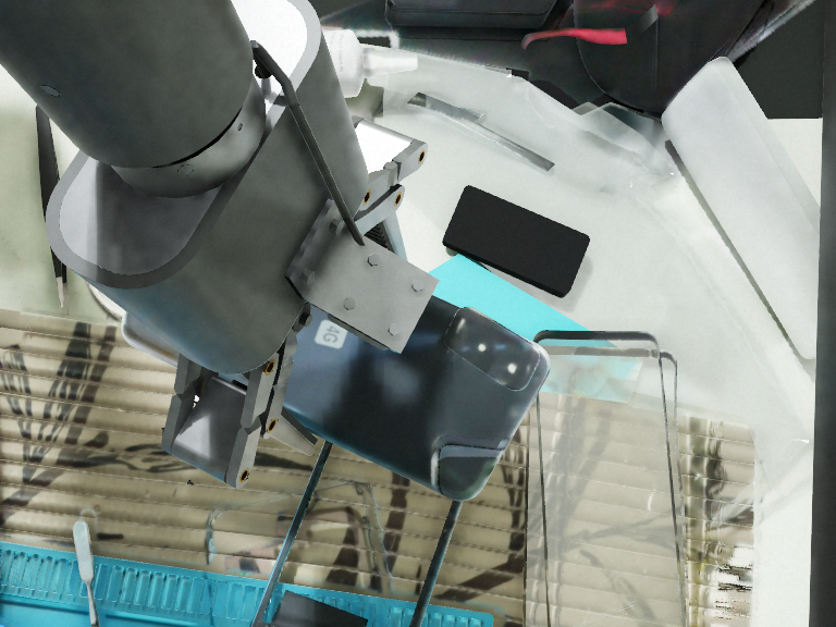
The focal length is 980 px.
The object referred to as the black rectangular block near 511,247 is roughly 72 millimetres long.
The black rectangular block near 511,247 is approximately 36 millimetres in width.
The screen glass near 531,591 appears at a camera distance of 475 millimetres.
